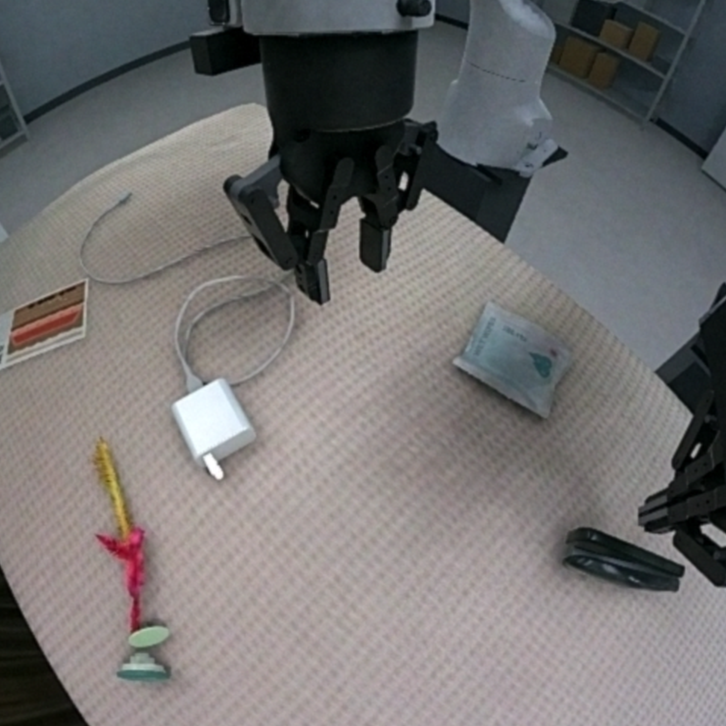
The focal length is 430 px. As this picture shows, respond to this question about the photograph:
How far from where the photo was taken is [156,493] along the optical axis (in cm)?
30.1

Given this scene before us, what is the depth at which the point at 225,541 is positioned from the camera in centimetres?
28.7

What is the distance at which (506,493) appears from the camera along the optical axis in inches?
12.57

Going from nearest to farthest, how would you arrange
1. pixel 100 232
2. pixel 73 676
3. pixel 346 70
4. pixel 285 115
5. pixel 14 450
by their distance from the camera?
pixel 346 70
pixel 285 115
pixel 73 676
pixel 14 450
pixel 100 232

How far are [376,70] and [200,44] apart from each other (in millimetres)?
105

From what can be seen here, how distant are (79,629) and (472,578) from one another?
12.36 inches

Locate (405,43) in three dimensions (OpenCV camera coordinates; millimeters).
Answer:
(18, -141, 151)

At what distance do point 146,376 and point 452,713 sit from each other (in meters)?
0.376

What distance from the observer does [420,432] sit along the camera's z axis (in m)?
0.343

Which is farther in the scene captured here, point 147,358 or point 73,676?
point 147,358

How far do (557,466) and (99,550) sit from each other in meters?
0.389

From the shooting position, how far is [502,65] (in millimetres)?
428

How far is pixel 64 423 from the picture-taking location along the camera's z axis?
324 mm

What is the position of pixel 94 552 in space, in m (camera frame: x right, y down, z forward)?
(-0.216, 0.146, 0.270)

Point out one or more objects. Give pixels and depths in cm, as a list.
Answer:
- black stapler (646, 575): 25.3 cm
- charging cable (275, 282): 37.1 cm
- colourful toy (149, 634): 22.6 cm
- illustrated card (25, 329): 37.2 cm
- white power adapter (219, 434): 30.2 cm

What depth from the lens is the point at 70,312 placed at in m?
0.385

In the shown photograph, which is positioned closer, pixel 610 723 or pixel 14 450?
pixel 610 723

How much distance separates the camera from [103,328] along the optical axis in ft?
1.244
